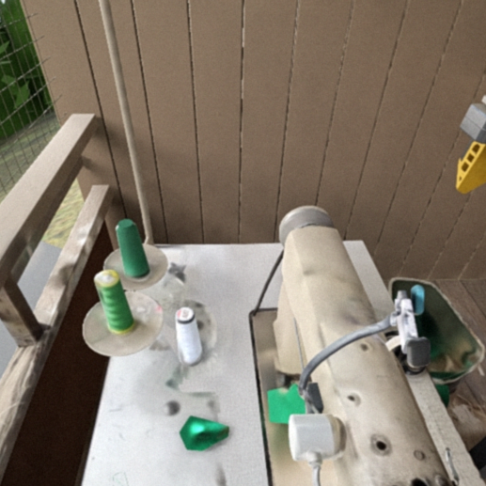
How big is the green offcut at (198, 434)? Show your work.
Actual span ≈ 6.2 cm
Edges: (180, 430), (220, 440)
Span in the image = √((220 − 180)² + (440 − 430)²) = 41 px
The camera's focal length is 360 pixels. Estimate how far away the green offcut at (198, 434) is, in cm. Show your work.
Distance = focal length × actual span ÷ span in the image = 360 × 6.2 ÷ 41 = 54.4 cm
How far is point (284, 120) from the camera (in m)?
1.278
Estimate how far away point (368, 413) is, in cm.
33.3
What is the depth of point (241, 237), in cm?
162.1
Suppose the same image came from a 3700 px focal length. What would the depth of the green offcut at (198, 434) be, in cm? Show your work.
Distance = focal length × actual span ÷ span in the image = 3700 × 6.2 ÷ 41 = 559.5 cm
